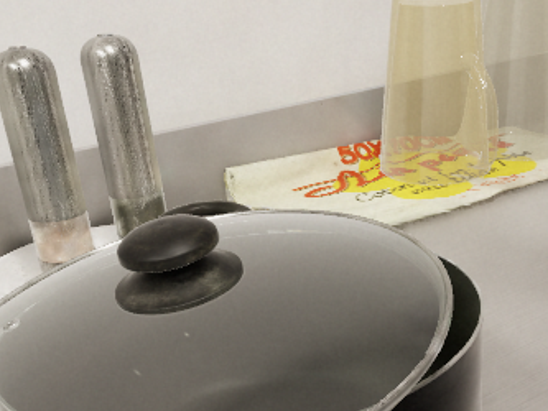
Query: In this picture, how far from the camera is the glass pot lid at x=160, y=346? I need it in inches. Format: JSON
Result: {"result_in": 12.3}
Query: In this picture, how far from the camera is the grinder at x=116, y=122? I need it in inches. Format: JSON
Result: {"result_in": 28.4}
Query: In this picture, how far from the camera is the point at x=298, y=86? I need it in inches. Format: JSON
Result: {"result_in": 39.8}
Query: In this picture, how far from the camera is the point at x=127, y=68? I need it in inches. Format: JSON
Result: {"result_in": 28.2}
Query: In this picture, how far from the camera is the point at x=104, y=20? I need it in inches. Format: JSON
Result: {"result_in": 34.1}
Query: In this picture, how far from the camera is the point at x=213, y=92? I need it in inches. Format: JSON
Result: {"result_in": 37.3}
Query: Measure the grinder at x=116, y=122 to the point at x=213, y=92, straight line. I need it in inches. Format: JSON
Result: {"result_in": 9.6}
